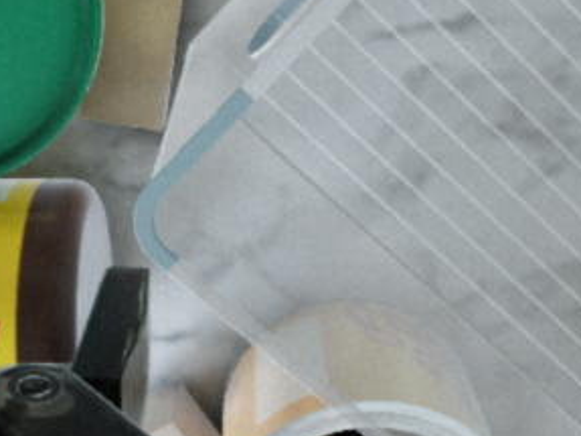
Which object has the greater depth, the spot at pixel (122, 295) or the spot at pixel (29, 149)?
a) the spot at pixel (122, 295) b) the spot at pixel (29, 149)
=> b
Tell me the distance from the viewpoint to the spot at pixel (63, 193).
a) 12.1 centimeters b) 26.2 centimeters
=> b
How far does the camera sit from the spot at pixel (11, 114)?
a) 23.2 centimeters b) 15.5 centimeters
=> a
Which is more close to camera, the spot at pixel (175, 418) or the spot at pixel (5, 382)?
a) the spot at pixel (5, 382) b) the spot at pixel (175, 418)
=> a
